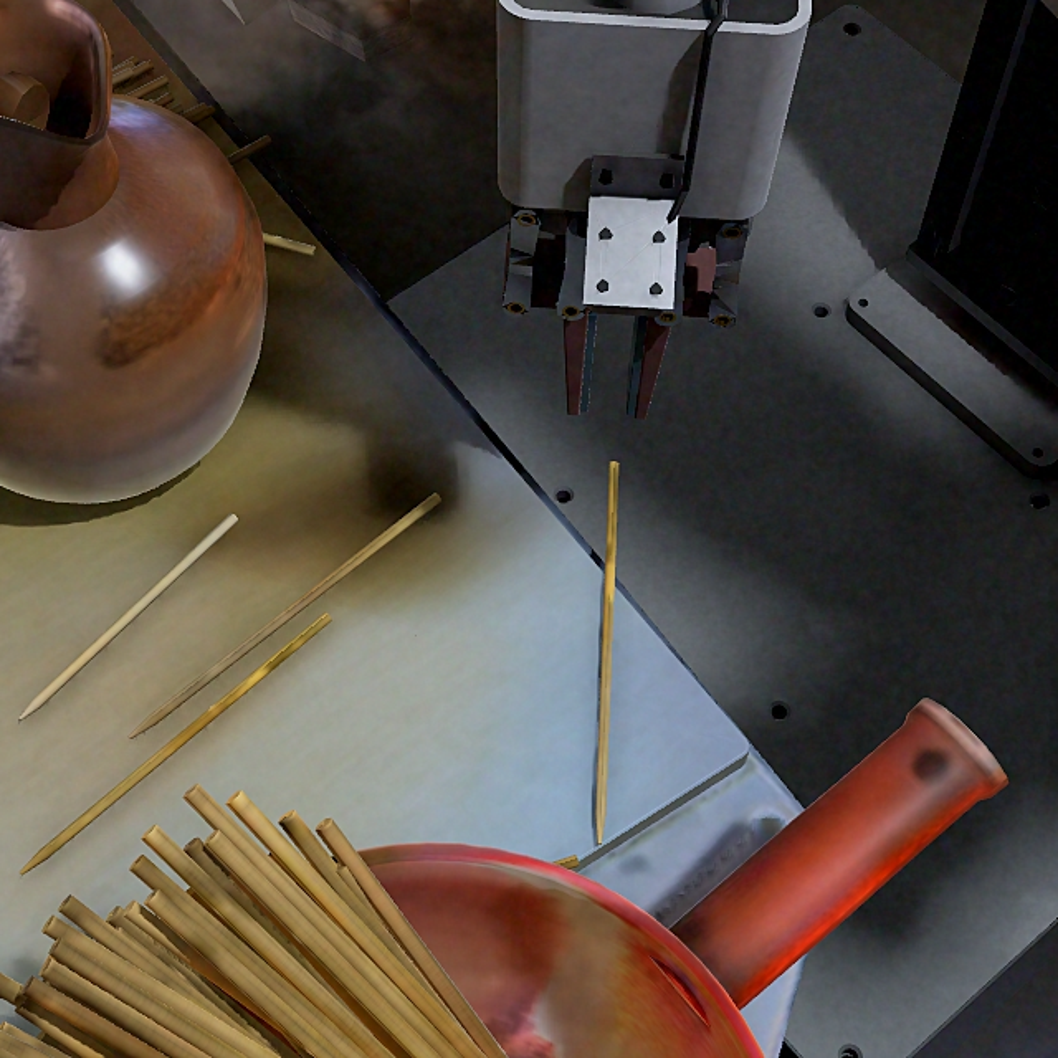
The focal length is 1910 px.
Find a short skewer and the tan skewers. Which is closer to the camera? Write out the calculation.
Short skewer: pixel (305, 637), depth ≈ 69.9 cm
Tan skewers: pixel (326, 924), depth ≈ 55.0 cm
Depths: 55.0 < 69.9
Answer: tan skewers
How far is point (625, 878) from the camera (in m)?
0.670
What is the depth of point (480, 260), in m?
1.247
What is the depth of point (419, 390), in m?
0.762
